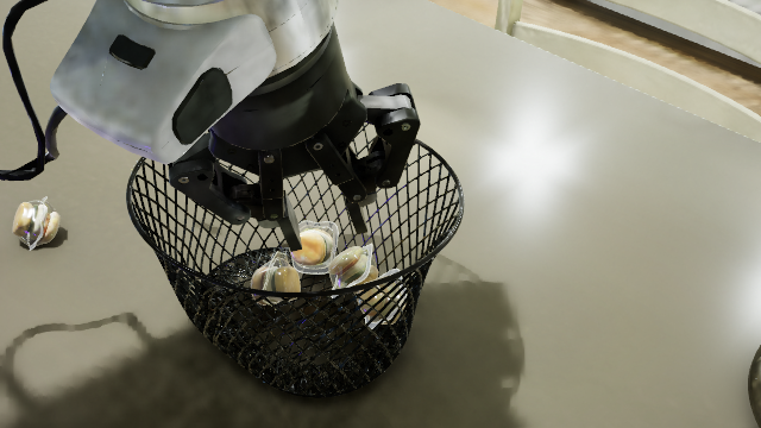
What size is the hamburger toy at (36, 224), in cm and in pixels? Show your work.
Real span ≈ 3.3 cm
Opposite edges: (21, 203), (49, 242)
Span in pixels = sqrt((49 - 21)^2 + (242 - 203)^2) = 48 px
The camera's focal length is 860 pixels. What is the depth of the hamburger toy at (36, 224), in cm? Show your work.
Distance from the camera = focal length * real span / span in pixels = 860 * 3.3 / 48 = 59.1 cm
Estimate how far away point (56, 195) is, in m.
0.67
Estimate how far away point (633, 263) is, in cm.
63.3
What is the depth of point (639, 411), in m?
0.53
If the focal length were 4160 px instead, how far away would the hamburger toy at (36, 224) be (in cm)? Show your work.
Distance from the camera = focal length * real span / span in pixels = 4160 * 3.3 / 48 = 286.0 cm
